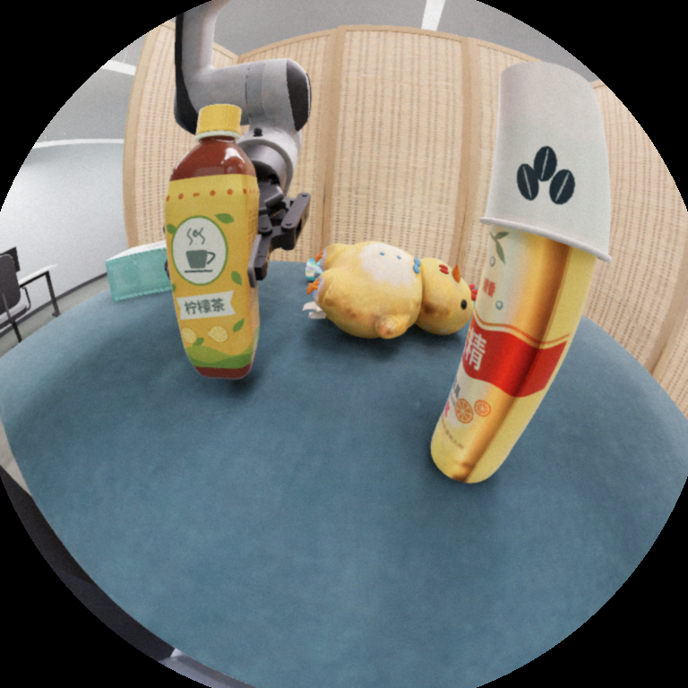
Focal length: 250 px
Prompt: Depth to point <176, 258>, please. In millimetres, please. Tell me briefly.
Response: Along the camera's viewing axis, point <176, 258> is 132 millimetres out.

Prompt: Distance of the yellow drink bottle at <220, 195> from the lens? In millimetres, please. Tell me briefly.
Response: The camera sees the yellow drink bottle at <220, 195> at a depth of 117 millimetres.

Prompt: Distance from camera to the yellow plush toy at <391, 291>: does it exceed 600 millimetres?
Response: no

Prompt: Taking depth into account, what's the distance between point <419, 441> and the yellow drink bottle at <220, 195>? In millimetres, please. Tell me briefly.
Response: The estimated distance from the yellow drink bottle at <220, 195> to point <419, 441> is 214 millimetres.

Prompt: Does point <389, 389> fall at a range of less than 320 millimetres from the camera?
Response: yes

